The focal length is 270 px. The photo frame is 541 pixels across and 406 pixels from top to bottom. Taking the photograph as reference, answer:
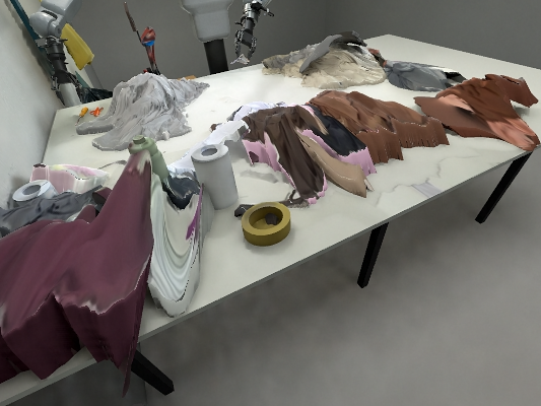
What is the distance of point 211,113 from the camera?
4.131ft

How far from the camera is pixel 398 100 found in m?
1.216

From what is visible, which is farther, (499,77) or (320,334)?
(320,334)

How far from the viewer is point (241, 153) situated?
3.249 feet

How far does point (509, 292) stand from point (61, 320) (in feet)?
6.135

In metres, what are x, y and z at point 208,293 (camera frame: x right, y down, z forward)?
(-0.136, 0.198, 0.592)

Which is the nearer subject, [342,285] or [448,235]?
[342,285]

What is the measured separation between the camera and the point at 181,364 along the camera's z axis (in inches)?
49.78

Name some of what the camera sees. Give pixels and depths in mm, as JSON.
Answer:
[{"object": "maroon garment", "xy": [105, 257], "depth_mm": 523}, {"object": "blue-grey garment", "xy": [402, 73], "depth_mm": 1320}]

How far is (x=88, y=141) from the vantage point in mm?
1140

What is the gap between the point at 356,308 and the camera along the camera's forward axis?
1405mm

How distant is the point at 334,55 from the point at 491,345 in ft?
5.196

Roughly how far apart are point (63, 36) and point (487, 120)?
6.693 ft

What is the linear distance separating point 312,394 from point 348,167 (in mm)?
975

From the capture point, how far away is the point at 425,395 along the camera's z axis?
1121 mm

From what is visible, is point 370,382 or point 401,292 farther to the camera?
point 401,292

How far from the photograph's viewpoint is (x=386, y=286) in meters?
1.479

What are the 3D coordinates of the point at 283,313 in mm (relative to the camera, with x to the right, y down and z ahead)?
(68, 571, 1411)
